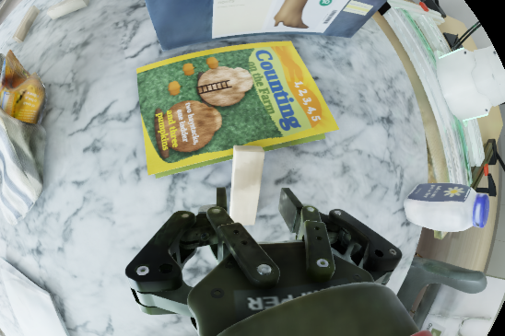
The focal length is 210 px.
Horizontal and vertical move so the jaws point at the book @ (219, 101), in cm? Answer in a sentence.
=> That's 2.6 cm to the left and 7.8 cm up.
What left-right shift would put the TCP in line with the wooden block @ (241, 189), in cm? Tell me briefly.
=> 0.8 cm to the left or so.
How far should you strafe to line up with point (401, 66), in cm? Tell me briefly.
=> Estimate: 28.8 cm to the right.
Sideways distance, fingertips to point (213, 202), in cm? Tell me briefly.
=> Should be 3.4 cm to the left.
How far to go forward till I'm level with the book @ (219, 101), in cm? Tell me briefly.
=> Still 5.5 cm.
In the eye-in-hand camera, how far vertically is the wooden block @ (241, 189) from the gripper's approach line, in cm? Tell me briefly.
=> Roughly 0.3 cm up.
